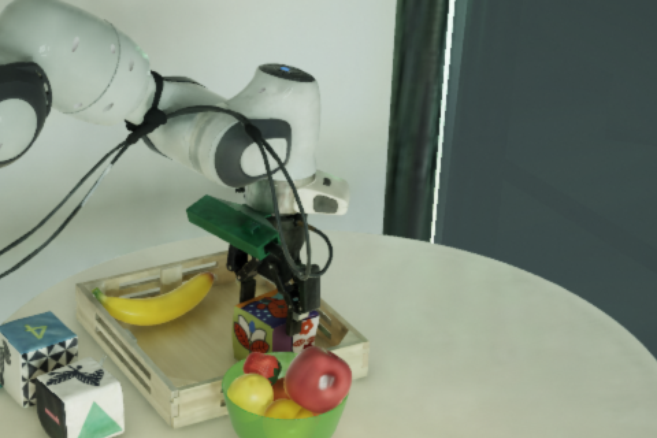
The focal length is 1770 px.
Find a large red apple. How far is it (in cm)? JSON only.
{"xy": [325, 377], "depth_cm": 207.1}
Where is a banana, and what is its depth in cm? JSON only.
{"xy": [199, 284], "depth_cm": 241.5}
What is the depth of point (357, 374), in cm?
230.0
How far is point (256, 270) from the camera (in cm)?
226.0
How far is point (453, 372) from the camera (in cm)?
233.1
